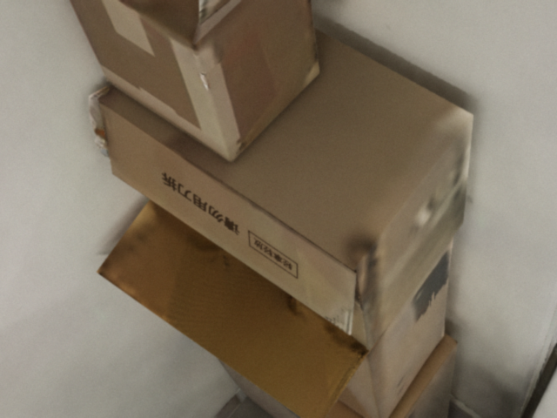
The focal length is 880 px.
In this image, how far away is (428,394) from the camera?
2.099 meters

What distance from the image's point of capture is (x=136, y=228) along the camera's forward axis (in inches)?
66.48

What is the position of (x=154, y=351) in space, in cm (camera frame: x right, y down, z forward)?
(-30.3, 34.8, 215.4)

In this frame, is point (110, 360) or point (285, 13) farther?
point (110, 360)

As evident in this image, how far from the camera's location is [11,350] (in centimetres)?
167.1

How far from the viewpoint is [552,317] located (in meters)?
1.777

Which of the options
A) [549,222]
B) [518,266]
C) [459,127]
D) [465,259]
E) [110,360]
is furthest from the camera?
[110,360]

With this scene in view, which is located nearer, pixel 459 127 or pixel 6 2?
pixel 6 2

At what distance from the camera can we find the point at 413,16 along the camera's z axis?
1316mm

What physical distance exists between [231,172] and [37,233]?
0.426m

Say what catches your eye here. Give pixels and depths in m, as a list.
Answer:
- carton (273, 260): 1.353 m

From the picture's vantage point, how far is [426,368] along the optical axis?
2043 millimetres

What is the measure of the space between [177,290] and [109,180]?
0.238m

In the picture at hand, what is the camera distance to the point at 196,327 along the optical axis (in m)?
1.577

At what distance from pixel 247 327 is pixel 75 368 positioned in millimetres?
529

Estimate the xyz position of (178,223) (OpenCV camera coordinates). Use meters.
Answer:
(-0.189, 0.027, 1.671)

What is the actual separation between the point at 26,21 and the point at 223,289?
1.952ft

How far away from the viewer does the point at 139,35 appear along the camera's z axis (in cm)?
118.0
